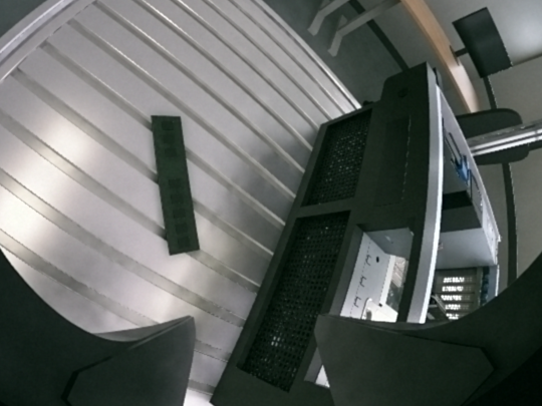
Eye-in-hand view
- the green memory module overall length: 133 mm
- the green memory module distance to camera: 272 mm
